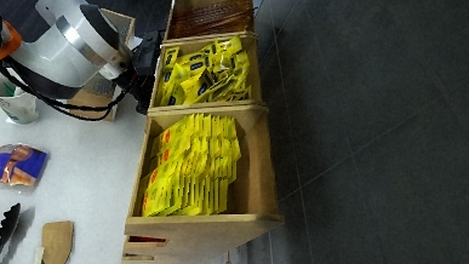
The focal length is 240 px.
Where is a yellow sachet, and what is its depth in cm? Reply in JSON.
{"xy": [178, 132], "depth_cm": 33.1}
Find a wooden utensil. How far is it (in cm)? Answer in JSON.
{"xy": [52, 244], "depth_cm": 49.4}
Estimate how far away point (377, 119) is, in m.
0.27
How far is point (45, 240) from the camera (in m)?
0.49
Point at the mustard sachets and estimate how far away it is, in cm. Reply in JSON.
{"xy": [215, 150], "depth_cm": 31.1}
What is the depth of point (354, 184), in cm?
28.5
